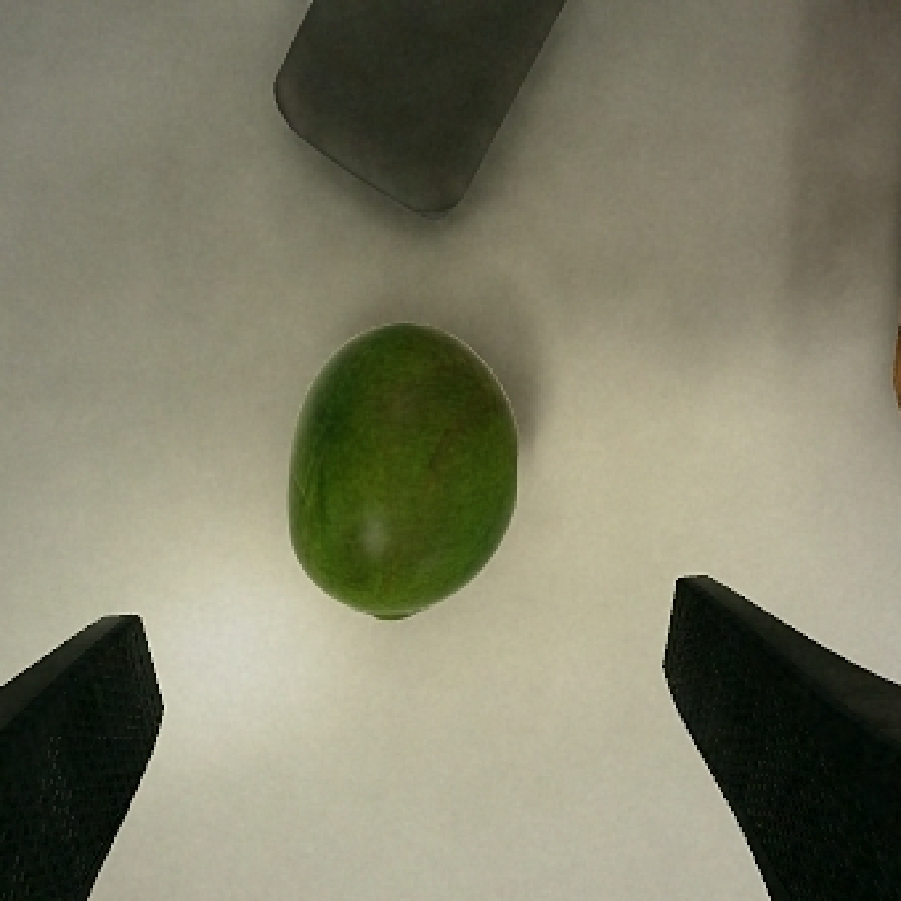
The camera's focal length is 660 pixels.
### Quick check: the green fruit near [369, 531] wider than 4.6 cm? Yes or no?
yes

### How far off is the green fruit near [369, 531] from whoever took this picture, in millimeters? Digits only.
163

